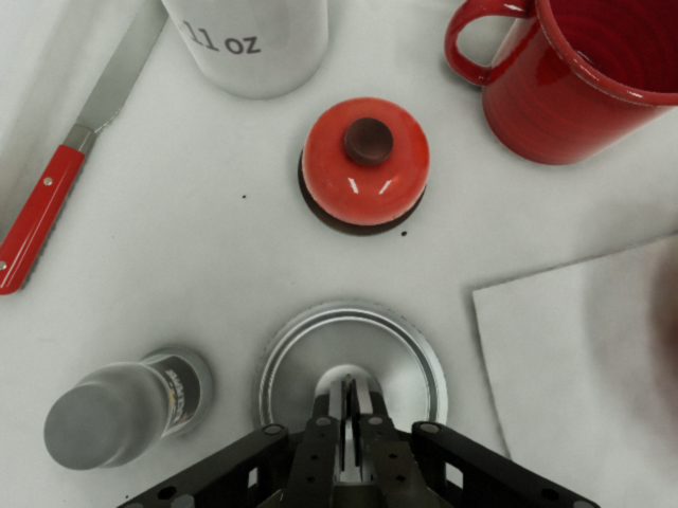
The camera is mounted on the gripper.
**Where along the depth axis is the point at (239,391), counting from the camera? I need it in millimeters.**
About 201 mm.

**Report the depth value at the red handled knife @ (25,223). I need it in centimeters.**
About 20.5 cm.

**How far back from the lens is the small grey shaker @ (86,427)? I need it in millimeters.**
About 131 mm.

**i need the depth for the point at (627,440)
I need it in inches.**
About 7.6 in.

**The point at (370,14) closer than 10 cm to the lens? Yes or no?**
No.

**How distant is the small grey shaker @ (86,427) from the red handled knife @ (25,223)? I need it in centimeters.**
About 13.2 cm.

